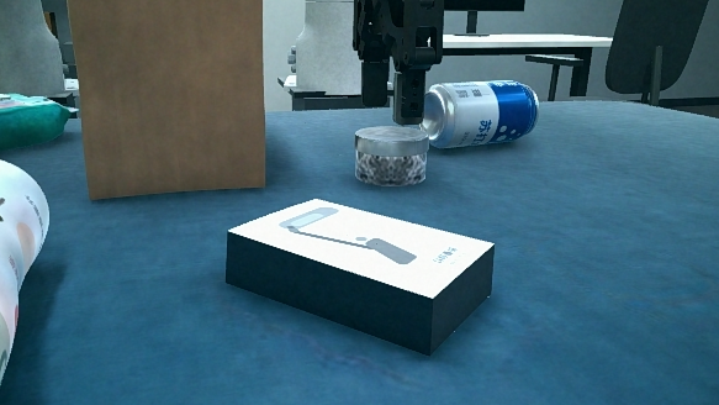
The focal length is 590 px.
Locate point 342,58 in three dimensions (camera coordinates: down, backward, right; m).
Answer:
(-0.226, -0.922, -0.027)

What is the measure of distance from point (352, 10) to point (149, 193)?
1.878 feet

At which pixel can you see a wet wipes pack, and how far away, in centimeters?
(4, 126), 55.0 centimeters

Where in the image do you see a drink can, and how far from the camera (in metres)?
[448, 119], 0.561 metres

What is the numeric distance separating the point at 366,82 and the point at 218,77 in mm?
137

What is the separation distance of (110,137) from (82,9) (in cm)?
8.6

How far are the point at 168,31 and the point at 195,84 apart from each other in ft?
0.130

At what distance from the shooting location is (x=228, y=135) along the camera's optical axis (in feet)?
1.430

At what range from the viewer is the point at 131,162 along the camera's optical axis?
0.422 m

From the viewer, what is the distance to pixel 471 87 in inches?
22.74

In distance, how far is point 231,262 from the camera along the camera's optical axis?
291mm

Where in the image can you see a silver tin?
(371, 172)

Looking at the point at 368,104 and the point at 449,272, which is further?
the point at 368,104

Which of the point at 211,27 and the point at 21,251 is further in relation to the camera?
the point at 211,27

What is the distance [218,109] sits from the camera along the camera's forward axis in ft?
1.402

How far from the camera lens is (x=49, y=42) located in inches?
33.30

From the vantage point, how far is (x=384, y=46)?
1.641 ft

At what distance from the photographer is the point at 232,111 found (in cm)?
43.1

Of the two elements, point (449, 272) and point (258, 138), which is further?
point (258, 138)

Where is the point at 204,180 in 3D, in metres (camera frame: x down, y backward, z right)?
(-0.016, -0.444, -0.118)
